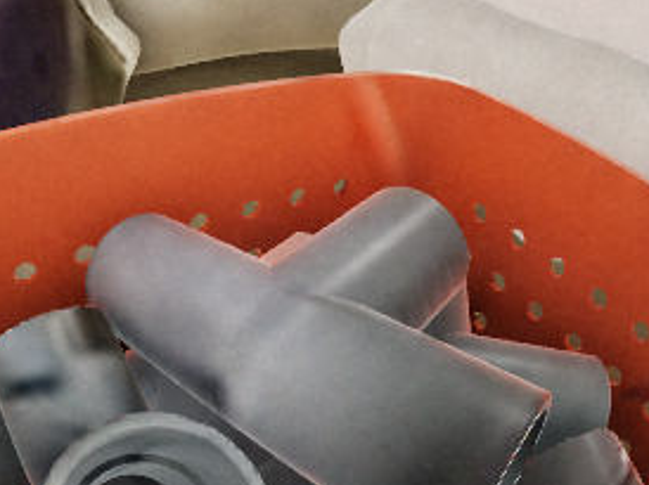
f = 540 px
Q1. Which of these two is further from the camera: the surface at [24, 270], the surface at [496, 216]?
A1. The surface at [24, 270].

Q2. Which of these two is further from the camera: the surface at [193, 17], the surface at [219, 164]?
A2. The surface at [193, 17].

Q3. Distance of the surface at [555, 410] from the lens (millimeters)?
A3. About 89 millimetres.

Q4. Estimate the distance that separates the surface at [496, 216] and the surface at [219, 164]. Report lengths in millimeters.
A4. About 64 millimetres.

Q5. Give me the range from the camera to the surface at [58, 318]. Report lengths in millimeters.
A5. About 78 millimetres.

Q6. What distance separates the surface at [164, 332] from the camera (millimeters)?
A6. About 76 millimetres.

